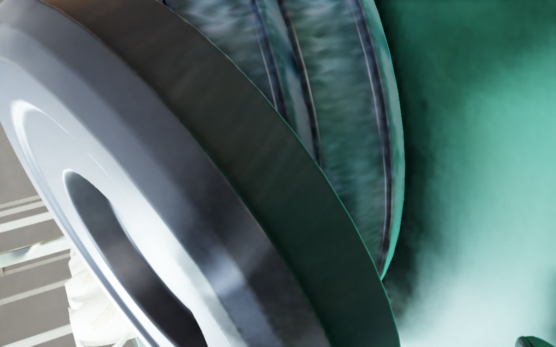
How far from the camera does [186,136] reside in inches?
3.25

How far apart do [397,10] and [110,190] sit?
71 mm

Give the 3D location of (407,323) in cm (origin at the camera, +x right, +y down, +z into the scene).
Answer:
(3.5, 4.1, 14.7)

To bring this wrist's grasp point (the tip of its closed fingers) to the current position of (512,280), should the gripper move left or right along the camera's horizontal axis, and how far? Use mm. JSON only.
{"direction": "right", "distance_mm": 40}

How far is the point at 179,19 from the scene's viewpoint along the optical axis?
0.319 feet

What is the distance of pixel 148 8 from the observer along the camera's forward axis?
3.89 inches

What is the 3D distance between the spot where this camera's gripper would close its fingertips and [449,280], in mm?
46

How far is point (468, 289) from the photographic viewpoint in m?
0.12

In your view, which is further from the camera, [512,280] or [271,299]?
[512,280]

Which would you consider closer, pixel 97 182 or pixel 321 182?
pixel 321 182

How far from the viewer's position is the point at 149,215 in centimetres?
9.1

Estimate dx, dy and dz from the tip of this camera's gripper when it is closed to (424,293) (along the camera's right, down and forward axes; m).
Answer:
(0.031, -0.007, 0.041)

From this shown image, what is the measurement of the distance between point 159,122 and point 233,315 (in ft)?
0.11

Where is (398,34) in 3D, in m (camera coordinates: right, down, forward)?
(0.026, -0.030, 0.118)

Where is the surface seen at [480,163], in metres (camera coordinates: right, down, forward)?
(0.039, -0.002, 0.105)

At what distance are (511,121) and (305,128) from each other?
0.04 metres

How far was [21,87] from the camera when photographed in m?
0.11

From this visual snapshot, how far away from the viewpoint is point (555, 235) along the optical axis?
0.303 feet

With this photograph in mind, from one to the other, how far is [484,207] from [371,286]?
30 millimetres

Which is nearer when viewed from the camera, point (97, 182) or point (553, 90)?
point (553, 90)

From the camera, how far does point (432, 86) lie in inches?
4.42

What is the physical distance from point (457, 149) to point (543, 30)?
1.23 inches

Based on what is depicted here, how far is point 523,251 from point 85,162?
0.289ft

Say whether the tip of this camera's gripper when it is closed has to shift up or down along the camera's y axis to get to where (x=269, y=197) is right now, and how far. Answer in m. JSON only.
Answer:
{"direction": "up", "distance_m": 0.033}

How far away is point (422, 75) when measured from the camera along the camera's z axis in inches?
4.49
